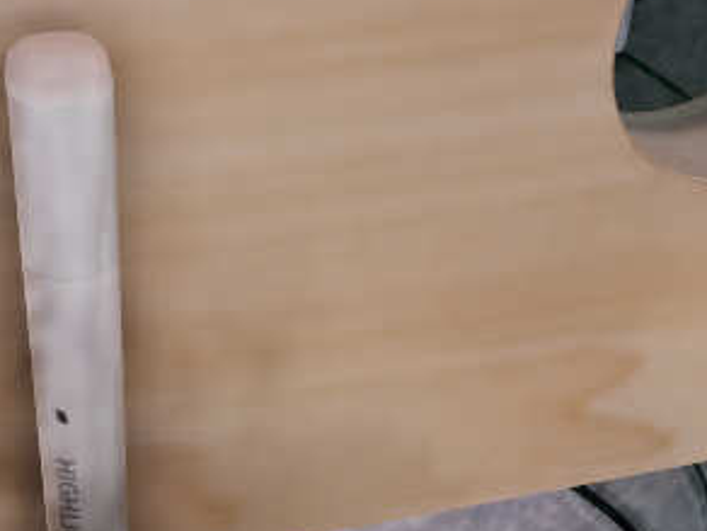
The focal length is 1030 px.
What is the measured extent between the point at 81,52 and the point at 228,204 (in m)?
0.035

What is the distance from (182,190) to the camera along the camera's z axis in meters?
0.137

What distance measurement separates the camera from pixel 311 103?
0.445ft

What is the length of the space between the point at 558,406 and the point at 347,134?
0.069 m

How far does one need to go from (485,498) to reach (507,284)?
0.155 feet

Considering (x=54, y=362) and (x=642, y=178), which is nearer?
(x=54, y=362)

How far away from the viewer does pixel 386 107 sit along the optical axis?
0.140 metres

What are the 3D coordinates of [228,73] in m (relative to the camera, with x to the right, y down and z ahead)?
(-0.016, -0.024, 0.130)

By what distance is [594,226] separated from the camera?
0.163m

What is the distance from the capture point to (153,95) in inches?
5.03

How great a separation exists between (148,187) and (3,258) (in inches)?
0.86

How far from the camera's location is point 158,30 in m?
0.123

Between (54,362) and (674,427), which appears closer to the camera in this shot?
(54,362)

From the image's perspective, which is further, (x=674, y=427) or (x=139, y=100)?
(x=674, y=427)

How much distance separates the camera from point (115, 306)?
13.0 cm

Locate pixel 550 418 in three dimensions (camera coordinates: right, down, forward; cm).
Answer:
(3.3, 2.6, 18.4)

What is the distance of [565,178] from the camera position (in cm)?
15.6

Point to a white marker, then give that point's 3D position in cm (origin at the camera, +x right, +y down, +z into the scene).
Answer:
[88,478], at (-3.8, 3.1, 14.3)
